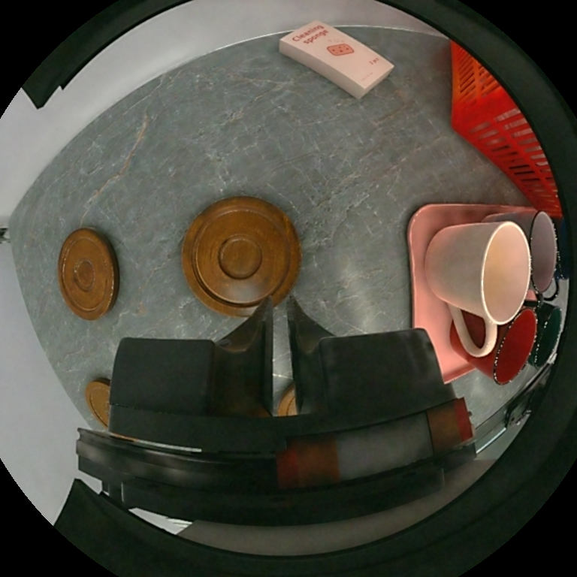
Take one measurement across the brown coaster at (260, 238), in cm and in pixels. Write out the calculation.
Physical span ≈ 10.9 cm
Edge pixels: (184, 275), (298, 235)
Apparent span = √((298 − 184)² + (275 − 235)²) = 121 px
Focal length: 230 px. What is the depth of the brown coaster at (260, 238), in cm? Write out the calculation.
Depth = focal length × physical span ÷ apparent span = 230 × 10.9 ÷ 121 = 20.7 cm
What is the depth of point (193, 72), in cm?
16.6
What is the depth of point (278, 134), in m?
0.189
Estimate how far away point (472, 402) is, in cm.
26.8
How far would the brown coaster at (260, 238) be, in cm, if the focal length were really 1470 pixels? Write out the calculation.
Depth = focal length × physical span ÷ apparent span = 1470 × 10.9 ÷ 121 = 132.4 cm
